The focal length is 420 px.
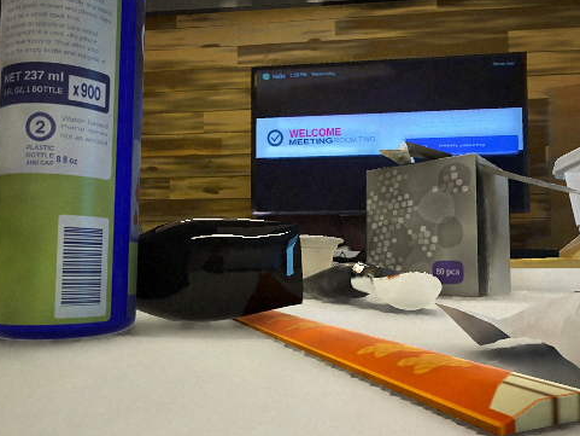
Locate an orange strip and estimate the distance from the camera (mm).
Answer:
[534,400], 61 mm

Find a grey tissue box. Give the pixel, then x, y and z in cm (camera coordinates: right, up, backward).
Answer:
[467, 245], at (15.8, -2.5, -37.7)

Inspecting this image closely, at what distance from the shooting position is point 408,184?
42.2 cm

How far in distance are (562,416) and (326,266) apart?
0.407 metres

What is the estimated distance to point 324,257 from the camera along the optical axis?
46.2 cm

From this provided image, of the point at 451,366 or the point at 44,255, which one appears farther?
the point at 44,255

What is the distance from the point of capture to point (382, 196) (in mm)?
439

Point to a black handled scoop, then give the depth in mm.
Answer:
(405, 285), 234 mm

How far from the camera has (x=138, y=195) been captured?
0.169 m

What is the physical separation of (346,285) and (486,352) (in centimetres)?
17.6

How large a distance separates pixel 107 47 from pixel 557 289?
0.534m

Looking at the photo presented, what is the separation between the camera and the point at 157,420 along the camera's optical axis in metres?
0.065

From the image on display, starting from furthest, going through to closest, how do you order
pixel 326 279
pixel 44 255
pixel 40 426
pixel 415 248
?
1. pixel 415 248
2. pixel 326 279
3. pixel 44 255
4. pixel 40 426

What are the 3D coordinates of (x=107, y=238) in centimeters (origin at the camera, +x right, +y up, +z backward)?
(-6.4, -0.8, -14.9)

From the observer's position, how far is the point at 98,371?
9.7cm

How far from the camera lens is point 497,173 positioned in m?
0.391

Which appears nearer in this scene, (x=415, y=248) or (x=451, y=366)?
(x=451, y=366)

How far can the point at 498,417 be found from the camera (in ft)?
0.195

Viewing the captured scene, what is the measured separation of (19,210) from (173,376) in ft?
0.283

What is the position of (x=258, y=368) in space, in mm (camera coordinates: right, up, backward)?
(-7, -36, -100)
